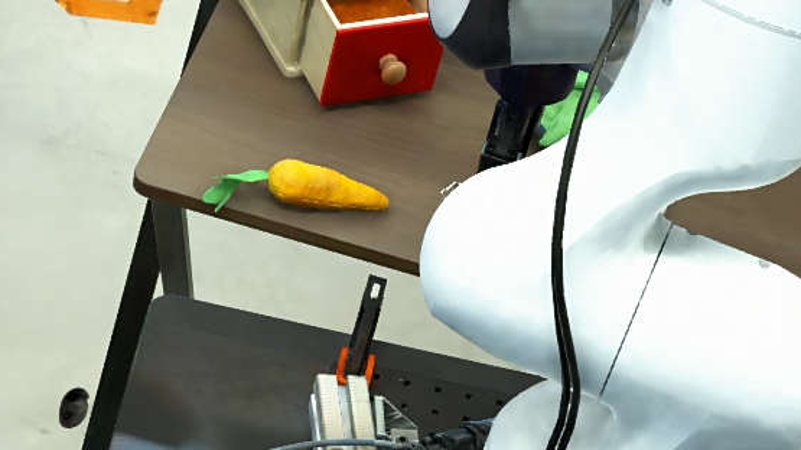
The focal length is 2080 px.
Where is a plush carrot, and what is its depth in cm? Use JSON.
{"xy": [321, 186], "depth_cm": 180.4}
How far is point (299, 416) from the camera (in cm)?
164.7
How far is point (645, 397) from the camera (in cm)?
116.1
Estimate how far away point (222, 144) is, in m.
1.86
